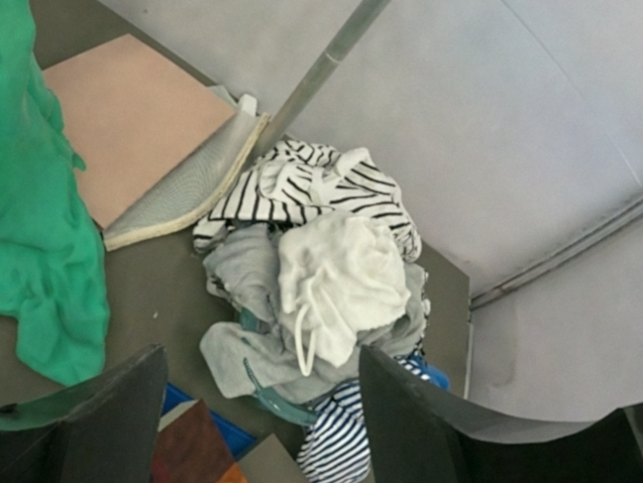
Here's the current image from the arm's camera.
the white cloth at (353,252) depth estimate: 0.415 m
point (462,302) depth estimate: 0.833 m
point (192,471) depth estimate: 0.312 m
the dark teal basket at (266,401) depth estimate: 0.397 m
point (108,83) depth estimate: 0.544 m
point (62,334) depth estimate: 0.364 m
